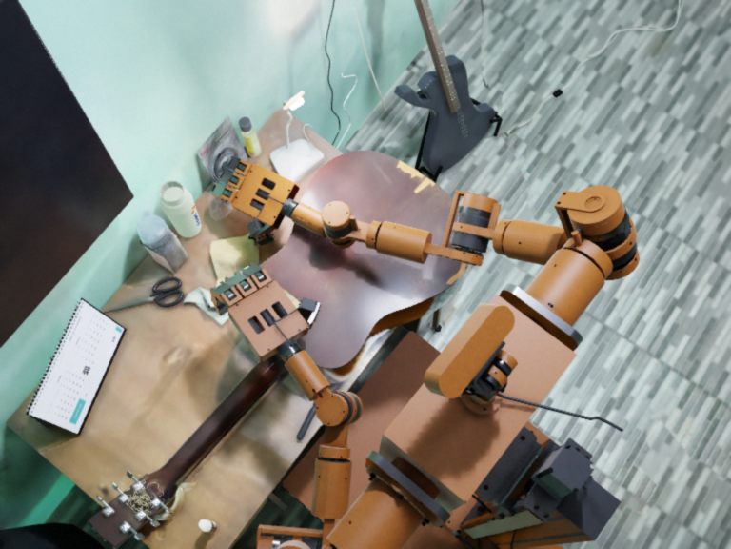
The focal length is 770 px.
Input: Where along the depth axis is the white rounded square slab at (289, 158), counting from the camera?
Options: 3.43 meters | 2.04 meters
Output: 2.04 meters
Input: Where along the depth axis is the white desk calendar at (91, 365), counting from the camera?
Options: 3.72 meters | 1.79 meters
Output: 1.79 meters
Input: Where along the depth axis is the dark electric guitar at (450, 125), counting from the camera?
Options: 1.66 meters | 1.05 meters | 2.62 meters
Output: 2.62 meters
